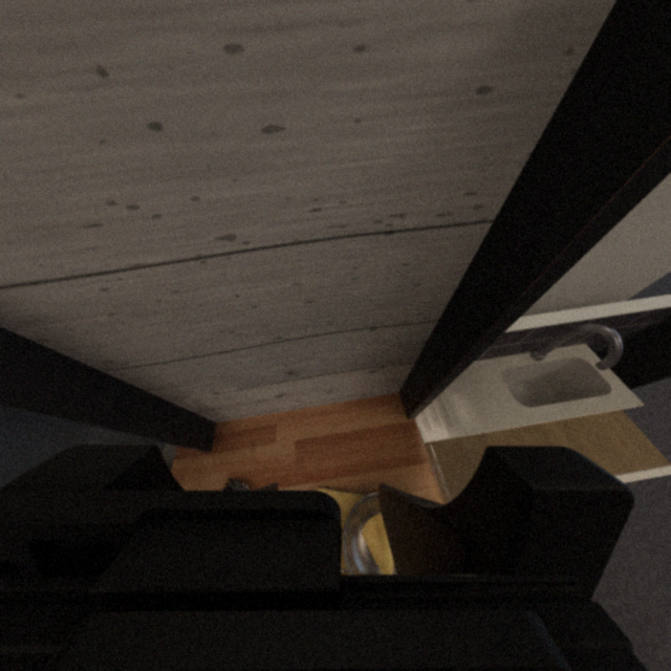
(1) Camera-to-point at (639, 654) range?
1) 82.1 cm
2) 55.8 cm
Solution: 2)
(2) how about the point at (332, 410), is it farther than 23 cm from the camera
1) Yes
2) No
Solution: 1)
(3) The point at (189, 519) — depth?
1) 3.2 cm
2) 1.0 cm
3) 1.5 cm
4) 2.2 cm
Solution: 1)
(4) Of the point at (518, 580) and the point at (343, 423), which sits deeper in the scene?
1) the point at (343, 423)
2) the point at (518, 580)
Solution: 1)
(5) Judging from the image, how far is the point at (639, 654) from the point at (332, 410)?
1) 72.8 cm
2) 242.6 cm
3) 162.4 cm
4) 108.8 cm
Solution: 4)
